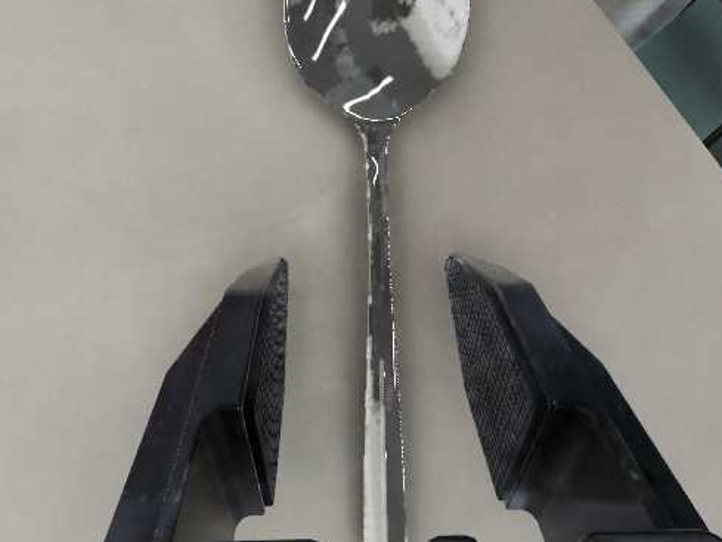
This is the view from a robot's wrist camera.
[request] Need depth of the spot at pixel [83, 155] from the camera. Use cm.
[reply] 11.5 centimetres
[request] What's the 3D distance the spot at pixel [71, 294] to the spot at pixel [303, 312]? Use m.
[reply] 0.064 metres
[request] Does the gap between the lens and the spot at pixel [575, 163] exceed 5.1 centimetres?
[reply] yes
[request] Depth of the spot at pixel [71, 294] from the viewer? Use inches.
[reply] 4.7 inches
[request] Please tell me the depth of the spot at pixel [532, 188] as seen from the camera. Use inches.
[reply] 4.9 inches
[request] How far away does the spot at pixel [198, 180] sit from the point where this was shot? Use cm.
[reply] 11.8 centimetres
